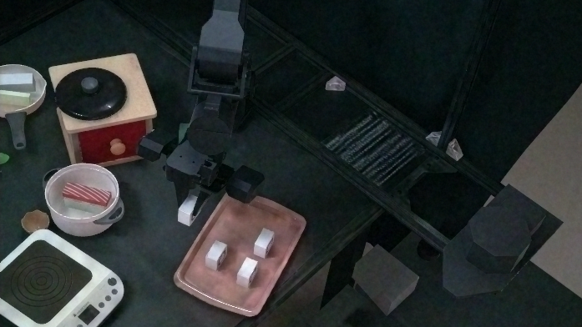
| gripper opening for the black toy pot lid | 0.12 m. |
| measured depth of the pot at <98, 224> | 1.40 m. |
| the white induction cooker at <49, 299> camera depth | 1.31 m. |
